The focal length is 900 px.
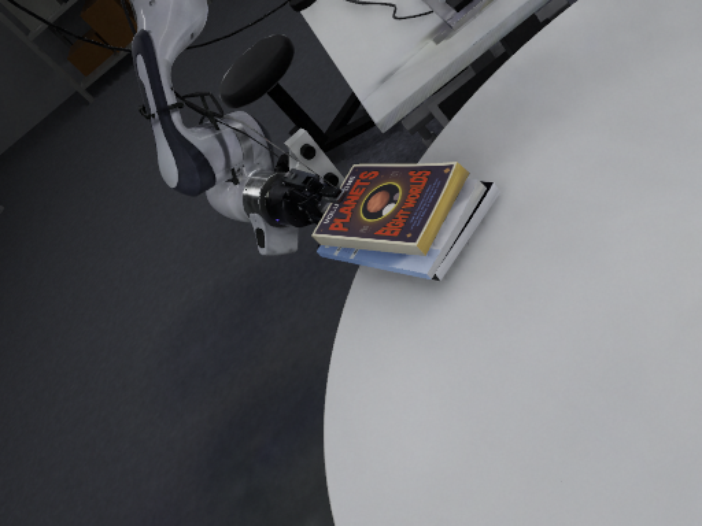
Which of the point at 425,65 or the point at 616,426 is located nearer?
the point at 616,426

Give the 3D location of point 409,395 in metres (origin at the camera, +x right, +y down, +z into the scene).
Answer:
(0.067, 0.153, 1.036)

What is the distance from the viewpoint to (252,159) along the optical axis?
142.0cm

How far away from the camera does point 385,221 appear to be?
1165 millimetres

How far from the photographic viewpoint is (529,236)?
1083 mm

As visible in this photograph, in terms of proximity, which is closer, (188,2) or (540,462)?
(540,462)

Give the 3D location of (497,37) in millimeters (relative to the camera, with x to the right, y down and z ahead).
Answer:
(230, -355, 1412)

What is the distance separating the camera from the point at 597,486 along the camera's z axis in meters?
0.807

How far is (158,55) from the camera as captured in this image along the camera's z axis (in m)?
1.355

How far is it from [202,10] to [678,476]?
0.990 m

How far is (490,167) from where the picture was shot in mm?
1224

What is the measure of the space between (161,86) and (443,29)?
0.483 metres

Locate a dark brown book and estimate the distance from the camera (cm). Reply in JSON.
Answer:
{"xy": [395, 226], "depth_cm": 114.6}

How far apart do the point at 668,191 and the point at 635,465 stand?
33.5 centimetres

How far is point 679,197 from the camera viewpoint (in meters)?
0.971

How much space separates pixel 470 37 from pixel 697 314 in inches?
28.08

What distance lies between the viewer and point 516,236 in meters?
1.098

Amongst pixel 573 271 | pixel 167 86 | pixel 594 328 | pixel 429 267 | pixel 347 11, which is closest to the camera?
pixel 594 328
